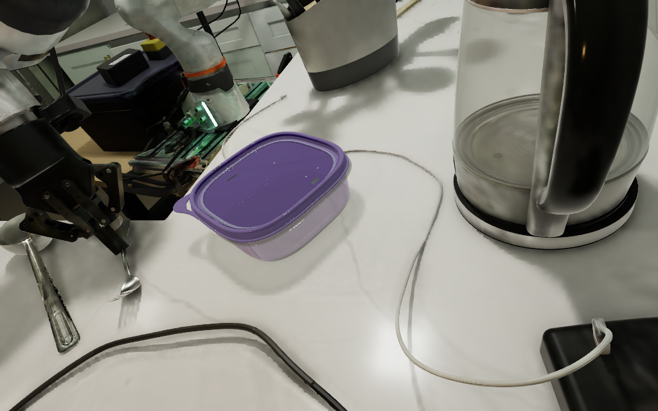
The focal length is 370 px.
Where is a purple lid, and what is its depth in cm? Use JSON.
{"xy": [270, 207], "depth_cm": 38.7}
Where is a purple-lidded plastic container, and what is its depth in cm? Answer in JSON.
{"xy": [316, 216], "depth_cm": 39.6}
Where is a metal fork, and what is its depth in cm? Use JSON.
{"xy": [130, 281], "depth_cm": 44.0}
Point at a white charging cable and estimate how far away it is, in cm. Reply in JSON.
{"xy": [601, 332], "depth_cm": 21.3}
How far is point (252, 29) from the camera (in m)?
1.730
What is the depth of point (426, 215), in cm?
39.3
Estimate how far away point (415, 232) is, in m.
0.381
